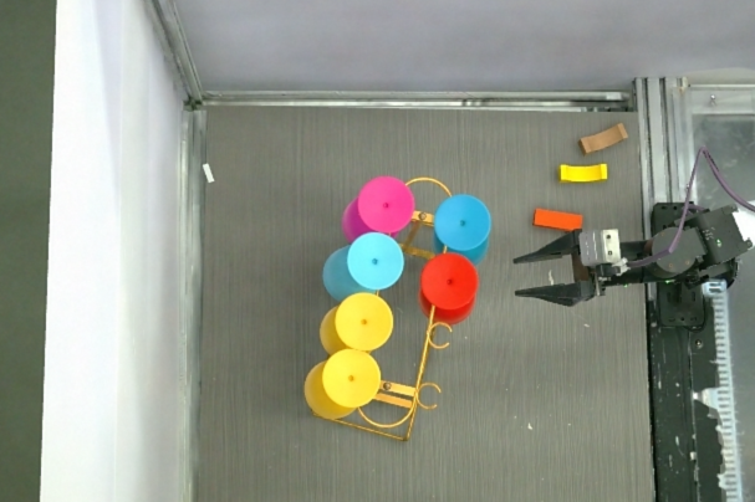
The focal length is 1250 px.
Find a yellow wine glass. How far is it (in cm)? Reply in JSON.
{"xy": [360, 312], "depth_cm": 161.8}
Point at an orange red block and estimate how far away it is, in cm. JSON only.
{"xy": [547, 219], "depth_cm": 200.1}
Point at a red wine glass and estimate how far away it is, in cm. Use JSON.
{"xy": [453, 283], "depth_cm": 164.4}
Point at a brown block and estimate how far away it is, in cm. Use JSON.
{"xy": [591, 147], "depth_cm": 202.4}
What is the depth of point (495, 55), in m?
1.930
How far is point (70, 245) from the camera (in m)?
1.102
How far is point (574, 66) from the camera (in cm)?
200.2
